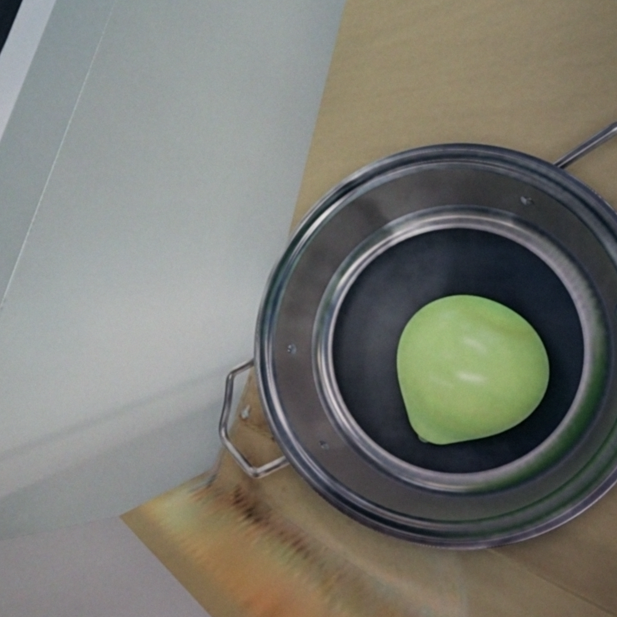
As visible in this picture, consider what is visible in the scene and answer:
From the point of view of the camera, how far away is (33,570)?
96 mm

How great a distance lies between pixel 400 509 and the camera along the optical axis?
0.303 ft

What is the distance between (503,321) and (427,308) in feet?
0.056

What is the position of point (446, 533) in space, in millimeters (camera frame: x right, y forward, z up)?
(29, 81, -47)

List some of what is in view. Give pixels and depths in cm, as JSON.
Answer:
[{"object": "pear", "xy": [463, 363], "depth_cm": 8.0}]

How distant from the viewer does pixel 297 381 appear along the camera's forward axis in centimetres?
12.7

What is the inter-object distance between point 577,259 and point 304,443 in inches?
3.50

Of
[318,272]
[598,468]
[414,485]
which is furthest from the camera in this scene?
[318,272]

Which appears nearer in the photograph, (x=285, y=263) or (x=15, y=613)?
(x=15, y=613)

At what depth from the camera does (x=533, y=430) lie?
0.098 m

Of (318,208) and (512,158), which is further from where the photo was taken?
(318,208)

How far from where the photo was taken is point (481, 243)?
0.116 metres

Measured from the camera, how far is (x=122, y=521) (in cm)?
12.6

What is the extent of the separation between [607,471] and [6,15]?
0.198 metres

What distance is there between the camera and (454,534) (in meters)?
0.079

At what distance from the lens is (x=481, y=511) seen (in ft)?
0.281

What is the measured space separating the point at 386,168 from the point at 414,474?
0.091 m

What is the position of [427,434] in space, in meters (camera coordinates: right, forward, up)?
(0.031, 0.098, -0.032)
